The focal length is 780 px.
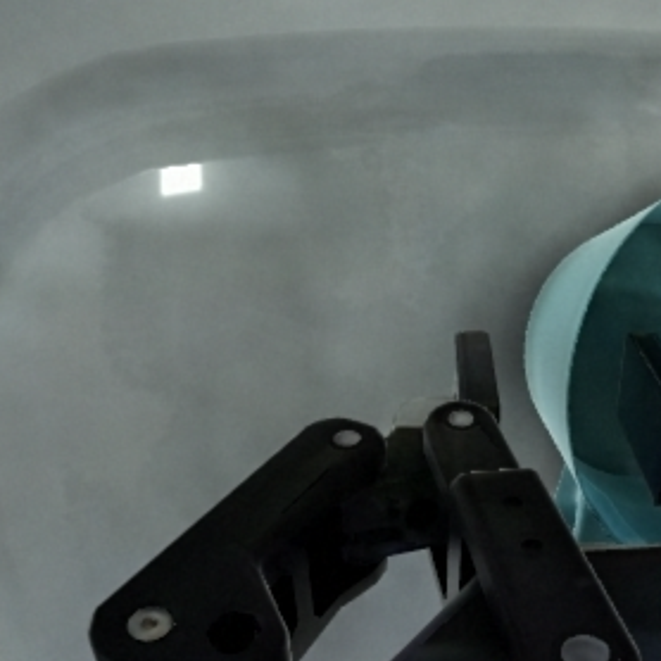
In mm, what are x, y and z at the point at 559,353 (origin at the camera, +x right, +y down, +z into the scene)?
(48, 5, 157)

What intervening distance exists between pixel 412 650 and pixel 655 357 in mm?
91

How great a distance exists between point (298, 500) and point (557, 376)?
2.91 inches

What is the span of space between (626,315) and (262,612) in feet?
0.504

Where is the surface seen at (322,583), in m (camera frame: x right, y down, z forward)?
(-0.002, 0.041, 0.121)

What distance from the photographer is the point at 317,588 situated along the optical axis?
12.0 cm

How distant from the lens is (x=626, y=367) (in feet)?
0.523

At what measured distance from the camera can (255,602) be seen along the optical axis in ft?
0.282

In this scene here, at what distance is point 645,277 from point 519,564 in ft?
0.469

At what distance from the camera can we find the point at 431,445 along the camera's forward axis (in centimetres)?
11.9

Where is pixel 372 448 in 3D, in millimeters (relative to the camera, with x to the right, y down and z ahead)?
(6, 18, 118)

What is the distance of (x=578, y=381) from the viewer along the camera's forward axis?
20.5cm

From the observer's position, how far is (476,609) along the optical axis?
86 millimetres

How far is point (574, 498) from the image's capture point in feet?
0.557

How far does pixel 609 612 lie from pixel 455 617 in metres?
0.019

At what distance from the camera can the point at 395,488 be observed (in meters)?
0.119

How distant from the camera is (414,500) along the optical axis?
121 mm
